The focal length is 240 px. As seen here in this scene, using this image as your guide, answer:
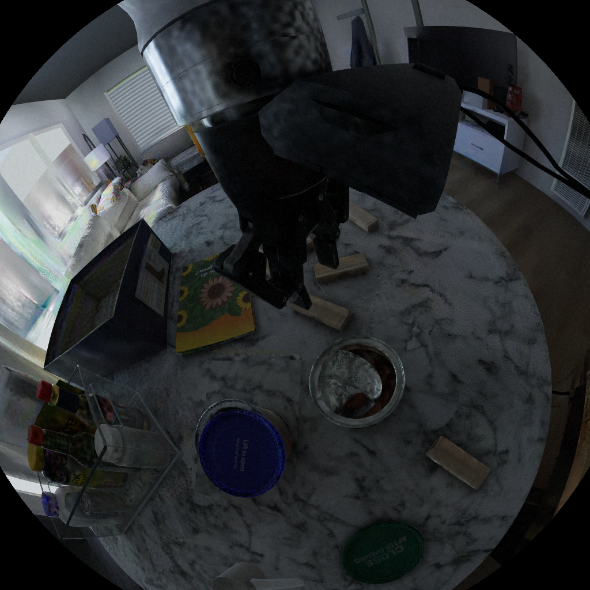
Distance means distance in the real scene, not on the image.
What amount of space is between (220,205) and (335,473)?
0.605 metres

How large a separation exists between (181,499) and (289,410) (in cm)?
20.5

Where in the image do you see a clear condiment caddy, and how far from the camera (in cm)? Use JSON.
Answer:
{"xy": [123, 481], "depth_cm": 16.3}

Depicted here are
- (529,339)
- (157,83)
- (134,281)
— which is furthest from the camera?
(134,281)

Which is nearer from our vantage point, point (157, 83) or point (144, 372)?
point (157, 83)

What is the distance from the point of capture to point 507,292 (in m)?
0.235

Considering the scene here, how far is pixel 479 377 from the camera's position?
19.9 centimetres

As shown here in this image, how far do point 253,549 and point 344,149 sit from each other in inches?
13.63

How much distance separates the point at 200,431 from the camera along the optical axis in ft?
0.651

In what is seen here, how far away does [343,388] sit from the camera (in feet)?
0.698

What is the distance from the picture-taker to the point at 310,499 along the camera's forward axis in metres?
0.182

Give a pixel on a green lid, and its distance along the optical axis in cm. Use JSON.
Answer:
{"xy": [373, 547], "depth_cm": 12.8}

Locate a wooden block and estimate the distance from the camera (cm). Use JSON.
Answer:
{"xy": [355, 211], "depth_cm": 38.0}

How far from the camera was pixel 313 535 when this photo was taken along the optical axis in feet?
0.508

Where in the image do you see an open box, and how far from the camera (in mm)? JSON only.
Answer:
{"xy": [129, 302], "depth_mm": 299}

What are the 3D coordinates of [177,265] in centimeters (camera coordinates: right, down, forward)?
(-25.9, -6.5, 47.1)

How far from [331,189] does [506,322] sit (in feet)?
0.909

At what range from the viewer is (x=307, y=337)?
0.963ft

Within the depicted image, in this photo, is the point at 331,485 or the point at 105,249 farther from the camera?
the point at 105,249

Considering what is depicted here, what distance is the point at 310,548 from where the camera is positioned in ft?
0.477

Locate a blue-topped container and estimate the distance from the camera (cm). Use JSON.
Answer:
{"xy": [242, 469], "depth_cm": 16.5}

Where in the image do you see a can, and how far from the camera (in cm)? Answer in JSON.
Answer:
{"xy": [335, 371], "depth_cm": 21.6}

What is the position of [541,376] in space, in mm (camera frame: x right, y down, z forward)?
(305, 101, 162)
